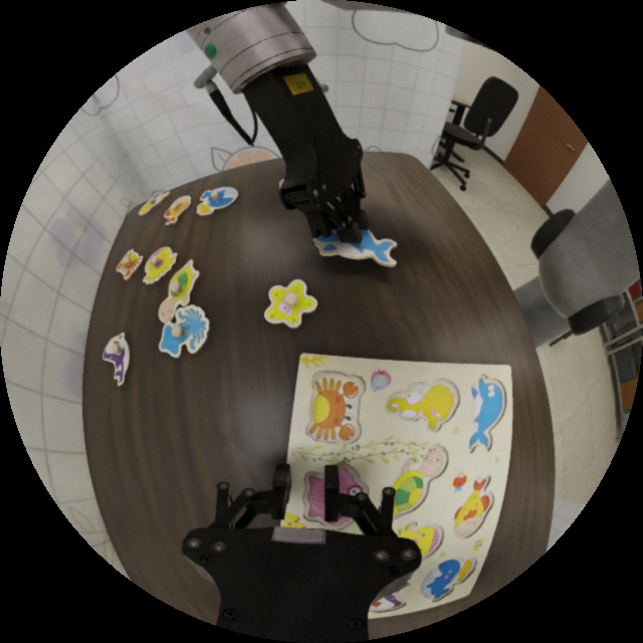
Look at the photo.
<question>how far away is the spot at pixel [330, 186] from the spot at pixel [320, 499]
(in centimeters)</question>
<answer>approximately 23.1 cm</answer>
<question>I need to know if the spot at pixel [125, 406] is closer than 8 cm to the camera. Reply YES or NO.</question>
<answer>NO</answer>
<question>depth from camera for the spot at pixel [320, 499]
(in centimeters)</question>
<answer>approximately 14.0 cm</answer>
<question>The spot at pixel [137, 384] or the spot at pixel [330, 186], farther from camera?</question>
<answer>the spot at pixel [137, 384]</answer>
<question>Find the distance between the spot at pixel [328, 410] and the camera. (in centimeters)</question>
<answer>approximately 16.9 cm</answer>
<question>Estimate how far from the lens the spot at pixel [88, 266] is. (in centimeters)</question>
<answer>approximately 20.6 cm</answer>
